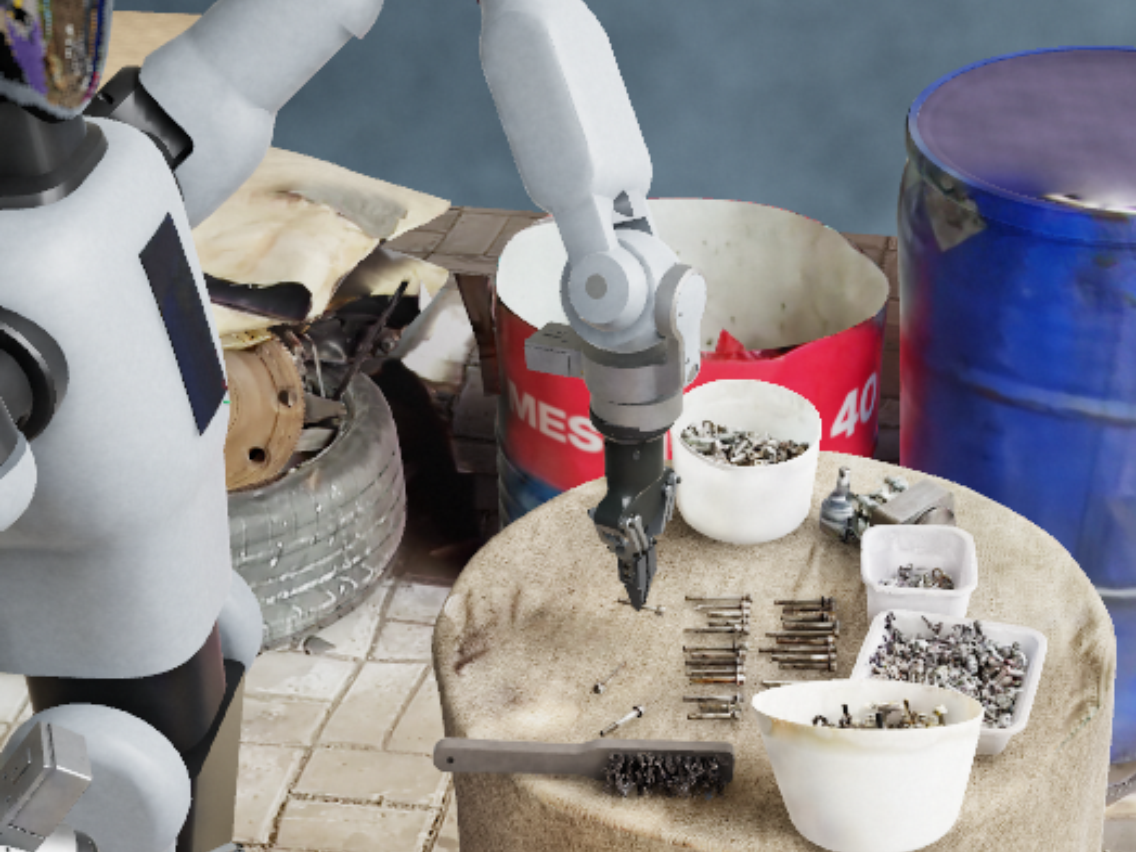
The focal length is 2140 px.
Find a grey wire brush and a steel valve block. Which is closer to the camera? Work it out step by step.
Grey wire brush: pixel (707, 759), depth ≈ 167.0 cm
Steel valve block: pixel (933, 499), depth ≈ 191.6 cm
Compare the depths: 167.0 < 191.6
Answer: grey wire brush
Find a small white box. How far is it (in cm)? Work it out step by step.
Location: (952, 556)
Endpoints: (861, 576), (977, 565)
Apparent span = √((977 - 861)² + (576 - 565)²) = 117 px
Actual span ≈ 10.2 cm
Depth = focal length · actual span / apparent span = 2140 · 10.2 / 117 = 186.6 cm
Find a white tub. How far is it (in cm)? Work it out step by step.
Location: (822, 770)
Endpoints: (771, 767), (970, 767)
Apparent span = 970 - 771 = 199 px
Actual span ≈ 15.0 cm
Depth = focal length · actual span / apparent span = 2140 · 15.0 / 199 = 161.3 cm
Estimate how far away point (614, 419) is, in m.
1.683
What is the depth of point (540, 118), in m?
1.605
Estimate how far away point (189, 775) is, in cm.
166.3
